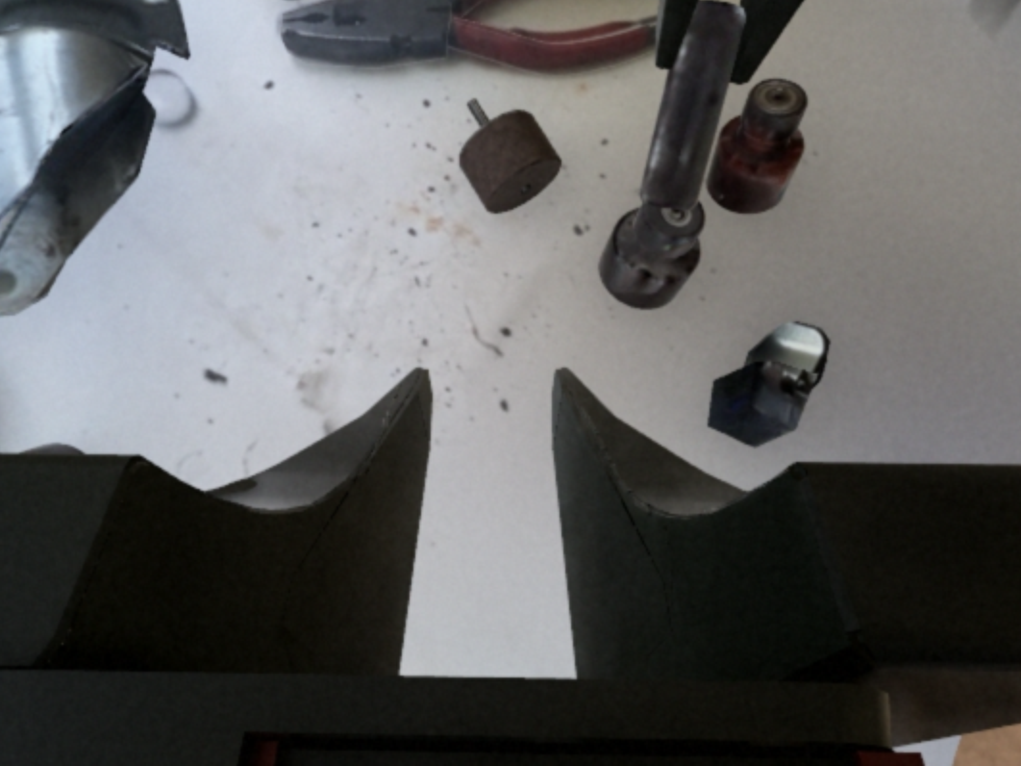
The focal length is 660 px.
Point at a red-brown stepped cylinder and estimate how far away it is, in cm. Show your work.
Location: (752, 179)
Edges: (719, 132), (800, 159)
Size in the image = √((800 − 719)² + (159 − 132)²) = 85 px
Physical size ≈ 3.4 cm
Depth = focal length × physical size ÷ size in the image = 660 × 3.4 ÷ 85 = 26.4 cm
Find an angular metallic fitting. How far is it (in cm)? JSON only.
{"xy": [756, 401], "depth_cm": 25.2}
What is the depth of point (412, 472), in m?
0.13
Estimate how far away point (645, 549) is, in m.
0.07
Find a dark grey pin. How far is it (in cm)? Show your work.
Location: (702, 72)
Edges: (661, 96), (720, 111)
Size in the image = √((720 − 661)² + (111 − 96)²) = 61 px
Physical size ≈ 1.2 cm
Depth = focal length × physical size ÷ size in the image = 660 × 1.2 ÷ 61 = 13.0 cm
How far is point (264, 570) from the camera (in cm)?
5.6
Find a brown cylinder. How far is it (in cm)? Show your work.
Location: (498, 145)
Edges: (470, 100), (532, 197)
Size in the image = √((532 − 470)² + (197 − 100)²) = 115 px
Physical size ≈ 4.8 cm
Depth = focal length × physical size ÷ size in the image = 660 × 4.8 ÷ 115 = 27.5 cm
